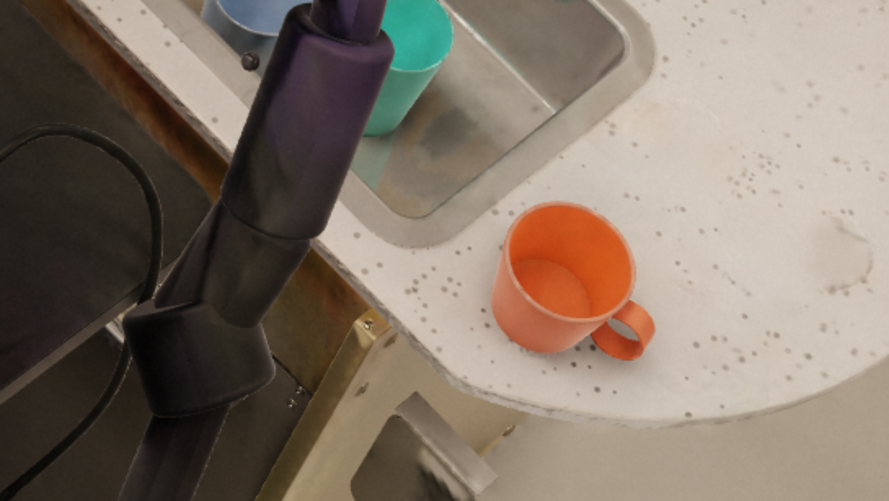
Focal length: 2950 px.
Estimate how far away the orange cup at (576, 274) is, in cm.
123.8
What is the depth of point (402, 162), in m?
1.37
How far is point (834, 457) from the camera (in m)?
1.95
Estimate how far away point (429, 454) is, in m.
1.34
